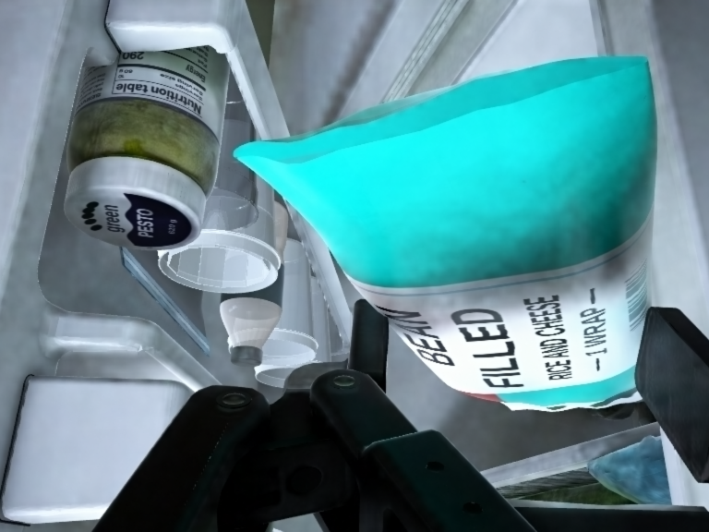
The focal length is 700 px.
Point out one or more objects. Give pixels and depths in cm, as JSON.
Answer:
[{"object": "jar", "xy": [142, 121], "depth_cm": 36.6}, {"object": "food packet", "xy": [466, 246], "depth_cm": 10.2}]

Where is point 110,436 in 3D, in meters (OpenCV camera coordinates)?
(-0.097, 0.068, 0.278)

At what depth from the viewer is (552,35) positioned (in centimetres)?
50.9

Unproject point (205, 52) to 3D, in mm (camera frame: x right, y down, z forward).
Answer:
(-87, -124, 406)

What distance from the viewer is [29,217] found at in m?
0.295

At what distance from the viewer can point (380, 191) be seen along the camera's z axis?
0.279 ft

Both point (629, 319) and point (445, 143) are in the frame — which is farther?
point (629, 319)

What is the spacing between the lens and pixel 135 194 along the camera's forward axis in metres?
0.359

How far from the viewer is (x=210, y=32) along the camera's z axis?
37.4 centimetres

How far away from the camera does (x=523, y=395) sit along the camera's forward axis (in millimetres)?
207

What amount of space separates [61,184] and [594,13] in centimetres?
33.3

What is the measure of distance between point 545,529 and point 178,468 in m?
0.050

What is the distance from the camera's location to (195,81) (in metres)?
0.393

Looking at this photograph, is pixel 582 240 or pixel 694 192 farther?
pixel 694 192

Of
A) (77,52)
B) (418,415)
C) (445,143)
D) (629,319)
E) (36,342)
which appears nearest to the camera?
(445,143)

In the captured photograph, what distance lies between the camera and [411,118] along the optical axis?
77 mm

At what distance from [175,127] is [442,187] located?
1.030 ft

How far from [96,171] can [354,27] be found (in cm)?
38.6
